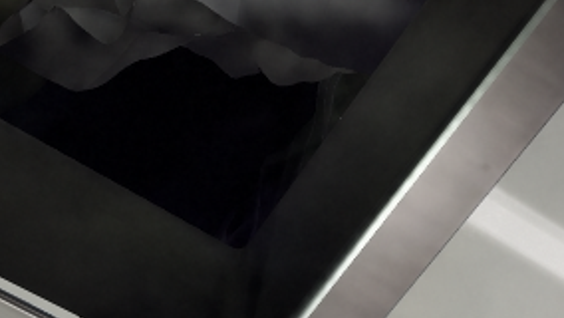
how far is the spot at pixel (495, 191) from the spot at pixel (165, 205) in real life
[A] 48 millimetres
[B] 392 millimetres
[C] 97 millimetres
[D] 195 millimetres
B
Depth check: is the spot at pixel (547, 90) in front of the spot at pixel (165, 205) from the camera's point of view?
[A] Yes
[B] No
A
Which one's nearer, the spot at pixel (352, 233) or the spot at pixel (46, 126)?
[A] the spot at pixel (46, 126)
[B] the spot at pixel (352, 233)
B
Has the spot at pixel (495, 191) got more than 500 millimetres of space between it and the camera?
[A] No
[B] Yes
A
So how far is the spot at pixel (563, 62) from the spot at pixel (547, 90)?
7 millimetres
